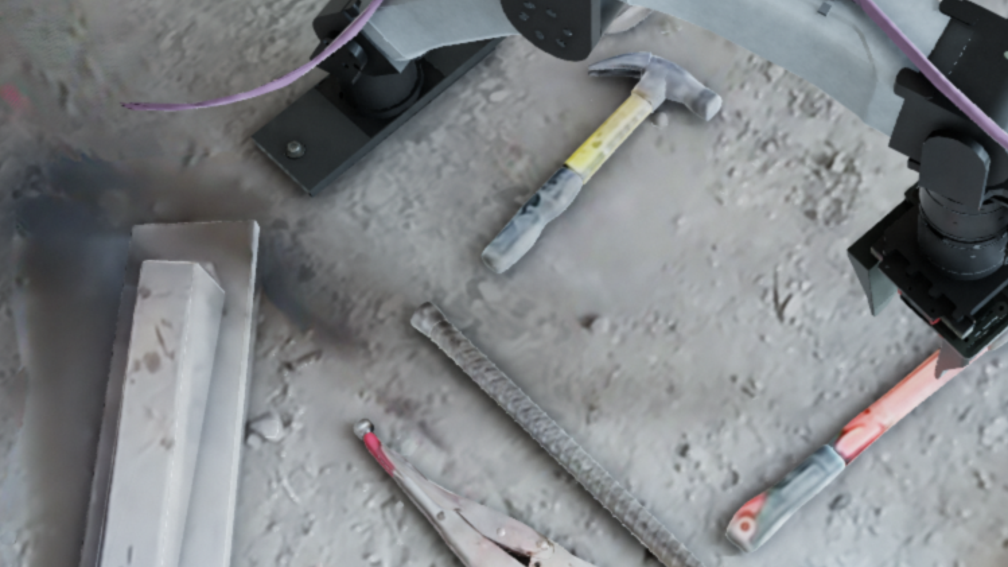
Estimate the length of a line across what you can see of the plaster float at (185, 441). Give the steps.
Physical size ≈ 10.1 cm
Edges: (99, 434), (239, 447)
Size in the image = √((239 − 99)² + (447 − 434)²) = 141 px
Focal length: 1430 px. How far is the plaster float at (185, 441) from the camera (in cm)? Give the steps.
Depth = focal length × physical size / size in the image = 1430 × 10.1 / 141 = 102.4 cm
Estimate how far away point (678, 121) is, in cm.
114.4
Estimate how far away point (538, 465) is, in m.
1.012
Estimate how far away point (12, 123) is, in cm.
116.6
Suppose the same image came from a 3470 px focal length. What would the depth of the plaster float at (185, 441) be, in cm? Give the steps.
Depth = focal length × physical size / size in the image = 3470 × 10.1 / 141 = 248.6 cm
